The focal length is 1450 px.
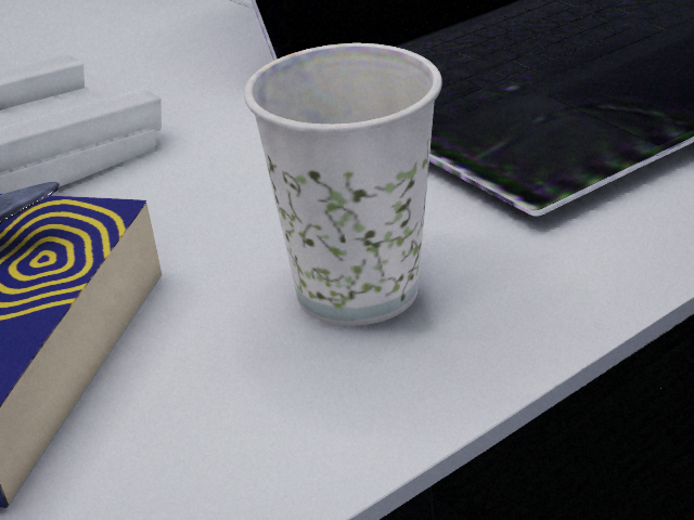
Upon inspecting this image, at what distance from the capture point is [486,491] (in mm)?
1698

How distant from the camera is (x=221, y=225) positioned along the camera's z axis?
0.785m

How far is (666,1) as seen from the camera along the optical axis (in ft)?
3.184

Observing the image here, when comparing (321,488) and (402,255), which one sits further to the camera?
(402,255)

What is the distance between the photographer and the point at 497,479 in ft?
5.625

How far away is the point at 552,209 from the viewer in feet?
2.474

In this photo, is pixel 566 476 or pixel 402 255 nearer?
pixel 402 255

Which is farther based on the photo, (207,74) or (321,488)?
(207,74)

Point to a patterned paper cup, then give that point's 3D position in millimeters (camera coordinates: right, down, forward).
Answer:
[343,100], at (-2, -77, 702)

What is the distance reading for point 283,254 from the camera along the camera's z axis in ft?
2.477

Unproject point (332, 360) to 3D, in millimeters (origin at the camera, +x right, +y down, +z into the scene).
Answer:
(-7, 46, 670)

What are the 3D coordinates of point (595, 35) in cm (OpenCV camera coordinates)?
(16.0, -14.5, 93.3)

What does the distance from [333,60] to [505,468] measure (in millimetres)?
1110

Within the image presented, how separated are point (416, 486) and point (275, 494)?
58mm

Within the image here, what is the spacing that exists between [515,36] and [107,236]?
0.364 m

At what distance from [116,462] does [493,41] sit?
1.440 feet

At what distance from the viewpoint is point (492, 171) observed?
78.7 centimetres

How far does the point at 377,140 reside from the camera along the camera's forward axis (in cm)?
62.8

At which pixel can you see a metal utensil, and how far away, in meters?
[37,192], 0.686 meters
